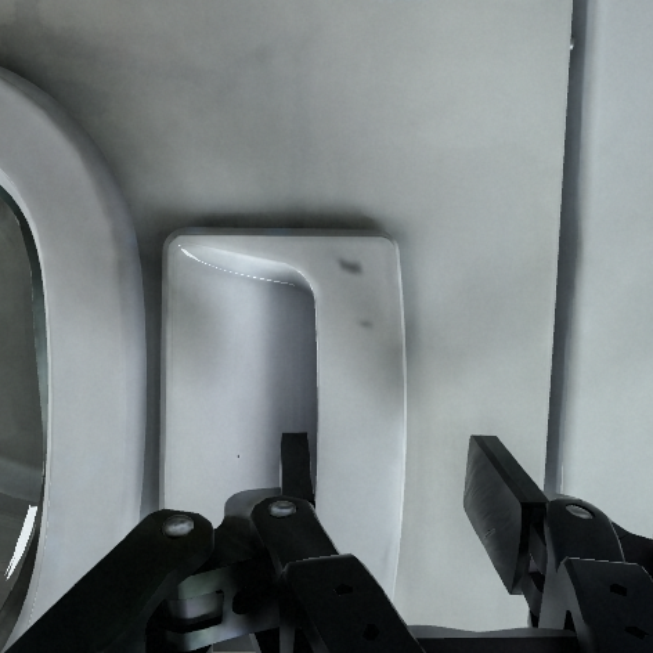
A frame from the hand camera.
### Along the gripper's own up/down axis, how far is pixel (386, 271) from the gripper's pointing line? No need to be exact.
5 cm up.

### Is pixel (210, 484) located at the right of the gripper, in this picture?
No.

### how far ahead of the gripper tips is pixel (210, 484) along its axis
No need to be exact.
2 cm.

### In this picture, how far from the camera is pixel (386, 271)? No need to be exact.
18 cm.

